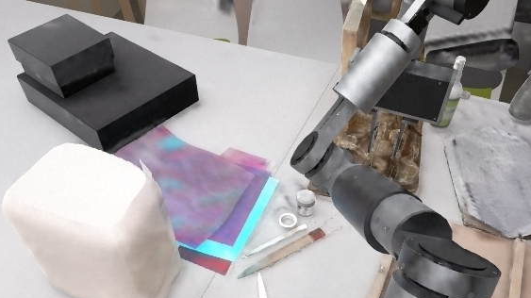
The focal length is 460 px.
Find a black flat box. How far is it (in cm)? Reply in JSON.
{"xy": [94, 107], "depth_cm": 130.3}
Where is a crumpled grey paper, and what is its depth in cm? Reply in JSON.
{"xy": [483, 160], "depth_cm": 126.8}
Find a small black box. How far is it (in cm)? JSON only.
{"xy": [60, 47], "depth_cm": 130.4}
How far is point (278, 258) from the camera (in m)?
1.070
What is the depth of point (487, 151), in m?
1.291
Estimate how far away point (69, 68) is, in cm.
128.6
